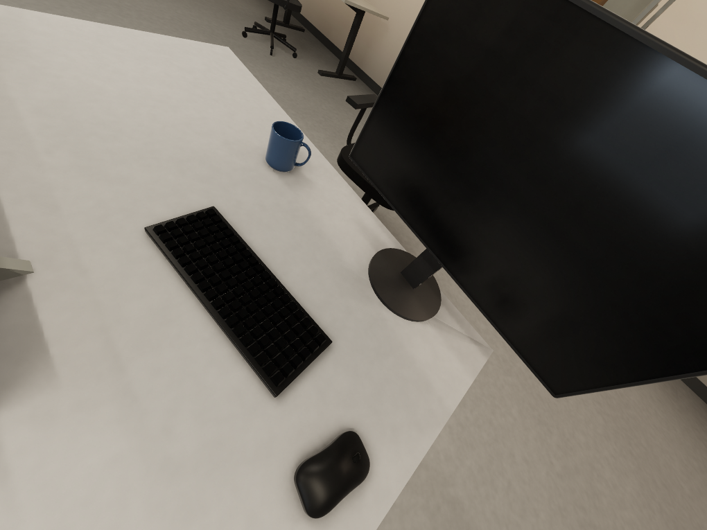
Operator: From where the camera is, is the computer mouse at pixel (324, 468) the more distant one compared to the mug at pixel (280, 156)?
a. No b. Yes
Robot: a.
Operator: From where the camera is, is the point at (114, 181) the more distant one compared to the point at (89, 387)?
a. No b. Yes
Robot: b.
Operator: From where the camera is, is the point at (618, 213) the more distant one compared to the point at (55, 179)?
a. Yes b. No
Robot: b.
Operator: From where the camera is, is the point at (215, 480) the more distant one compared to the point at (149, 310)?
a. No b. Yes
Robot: a.
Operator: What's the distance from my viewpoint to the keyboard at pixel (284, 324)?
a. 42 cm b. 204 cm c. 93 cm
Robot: a.
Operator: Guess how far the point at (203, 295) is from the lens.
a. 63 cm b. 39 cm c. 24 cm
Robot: b.
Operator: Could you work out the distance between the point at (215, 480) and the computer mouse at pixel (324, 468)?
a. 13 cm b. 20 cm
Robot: a.
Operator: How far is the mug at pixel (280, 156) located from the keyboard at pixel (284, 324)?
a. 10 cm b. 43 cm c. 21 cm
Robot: b.
